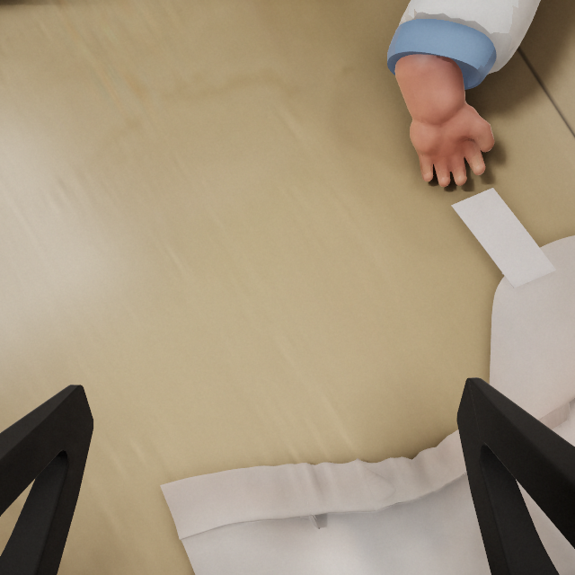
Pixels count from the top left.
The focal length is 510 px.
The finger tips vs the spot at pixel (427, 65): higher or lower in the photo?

Lower

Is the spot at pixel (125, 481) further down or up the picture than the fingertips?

Down

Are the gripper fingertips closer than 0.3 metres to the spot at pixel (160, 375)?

Yes

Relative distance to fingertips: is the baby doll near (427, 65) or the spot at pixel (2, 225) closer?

baby doll near (427, 65)

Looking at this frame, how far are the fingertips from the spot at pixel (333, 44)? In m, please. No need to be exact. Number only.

0.23

